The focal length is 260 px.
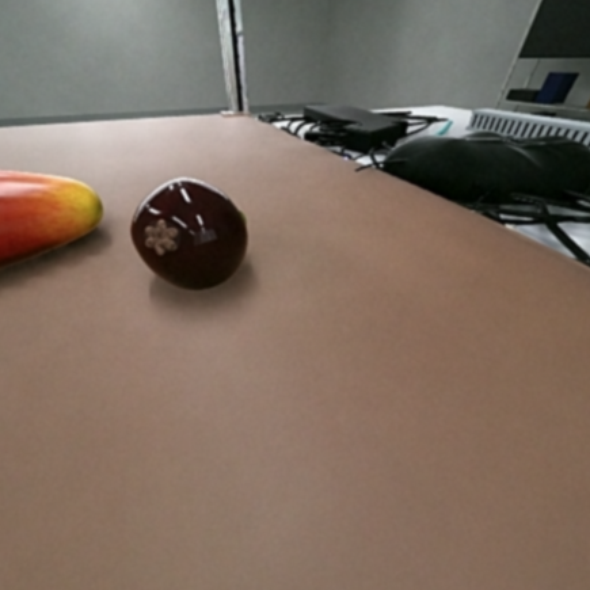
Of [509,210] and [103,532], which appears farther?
[509,210]

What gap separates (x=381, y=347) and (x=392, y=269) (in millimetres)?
64

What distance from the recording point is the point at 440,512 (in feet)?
0.300

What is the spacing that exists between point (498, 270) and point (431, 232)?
5.2 cm

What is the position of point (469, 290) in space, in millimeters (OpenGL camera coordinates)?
(104, 7, -159)

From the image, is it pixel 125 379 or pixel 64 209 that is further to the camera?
pixel 64 209

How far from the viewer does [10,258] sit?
6.09 inches

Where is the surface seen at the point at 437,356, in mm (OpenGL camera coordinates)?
(66, -25, -129)

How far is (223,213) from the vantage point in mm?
129

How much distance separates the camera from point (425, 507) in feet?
0.302

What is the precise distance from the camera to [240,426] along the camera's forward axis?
0.347 ft

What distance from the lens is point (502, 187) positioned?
245mm

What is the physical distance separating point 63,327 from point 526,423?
20.9 centimetres

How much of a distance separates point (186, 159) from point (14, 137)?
0.351 meters

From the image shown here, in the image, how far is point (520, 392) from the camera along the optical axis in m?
0.118

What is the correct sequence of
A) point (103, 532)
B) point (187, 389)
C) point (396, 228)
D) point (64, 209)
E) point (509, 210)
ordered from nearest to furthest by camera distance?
point (103, 532) → point (187, 389) → point (64, 209) → point (396, 228) → point (509, 210)

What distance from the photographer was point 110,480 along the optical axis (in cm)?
9.4
